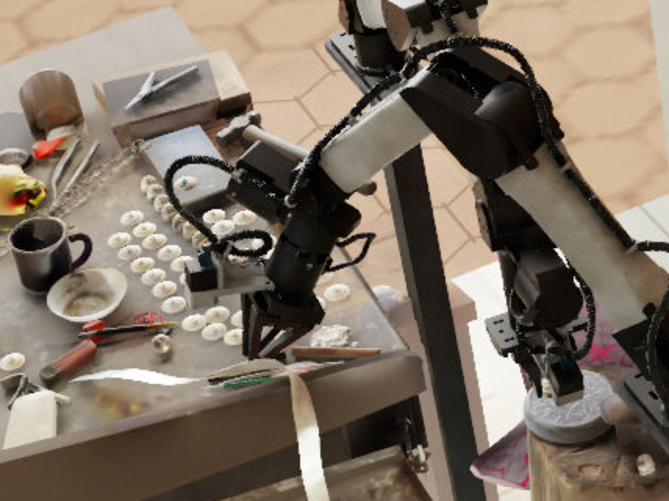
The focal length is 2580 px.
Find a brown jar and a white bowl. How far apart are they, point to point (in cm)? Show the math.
Brown jar: at (55, 111), depth ≈ 319.5 cm
White bowl: at (107, 292), depth ≈ 294.6 cm
Difference across the image ≈ 22.8 cm
Depth difference = 319.5 − 294.6 = 24.9 cm
Straight-line distance = √(difference across the image² + depth difference²) = √(22.8² + 24.9²) = 33.8 cm
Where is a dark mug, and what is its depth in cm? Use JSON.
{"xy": [42, 258], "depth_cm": 294.5}
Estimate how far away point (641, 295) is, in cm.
248.0
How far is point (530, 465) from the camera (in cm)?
291.8
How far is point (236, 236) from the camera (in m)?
2.71
